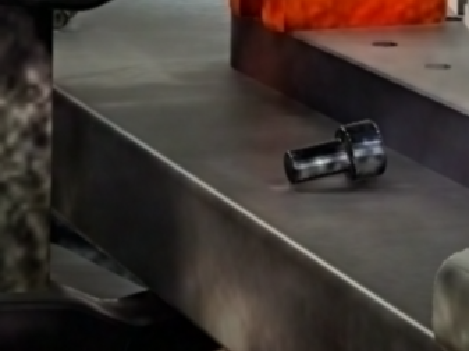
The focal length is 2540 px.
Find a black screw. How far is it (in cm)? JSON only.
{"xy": [345, 152], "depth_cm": 42.5}
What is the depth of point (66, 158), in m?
0.501
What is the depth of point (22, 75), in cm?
49.1
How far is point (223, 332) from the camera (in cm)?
41.9
